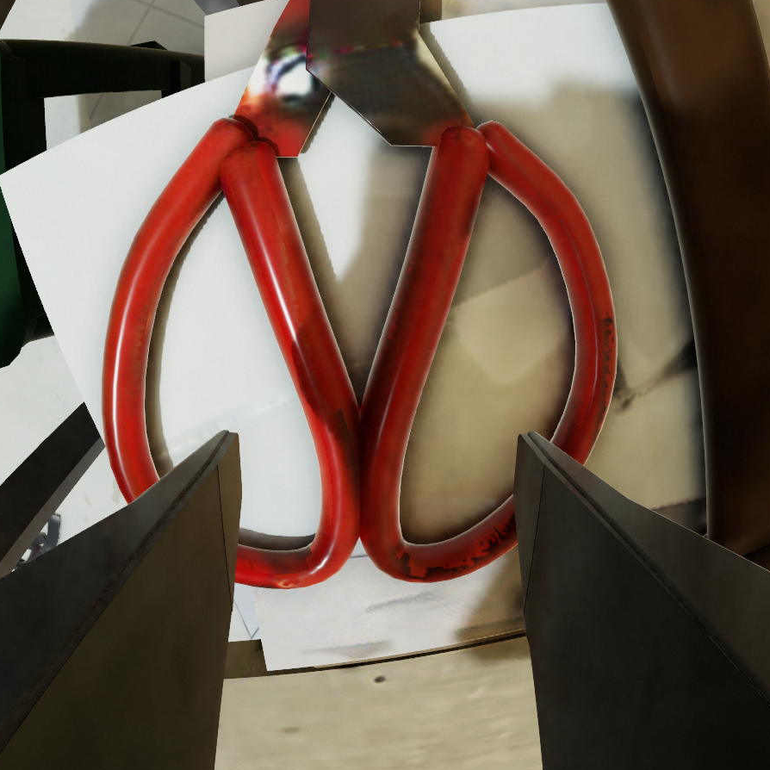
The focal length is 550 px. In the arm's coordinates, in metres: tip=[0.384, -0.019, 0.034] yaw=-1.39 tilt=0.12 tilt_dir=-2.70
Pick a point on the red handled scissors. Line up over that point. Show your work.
Red handled scissors: at (381, 54)
Going straight down, the gripper lands at: (373, 445)
Error right in the picture ~ 0.001 m
Error up in the picture ~ 0.077 m
Picture right, in the arm's axes = (cos(yaw), sin(yaw)) = (cos(-1.39), sin(-1.39)) = (0.180, -0.984)
Picture up, in the arm's axes = (-sin(yaw), cos(yaw)) = (0.984, 0.180)
Move = error right * picture right + error up * picture up = 0.001 * (0.180, -0.984) + 0.077 * (0.984, 0.180) = (0.076, 0.013) m
Goal = tip + move = (0.384, -0.019) + (0.076, 0.013) = (0.460, -0.006) m
Distance to move = sqrt(0.076**2 + 0.013**2) = 0.077 m
Lined up already (within 0.02 m)? 0.077 >= 0.02, so no
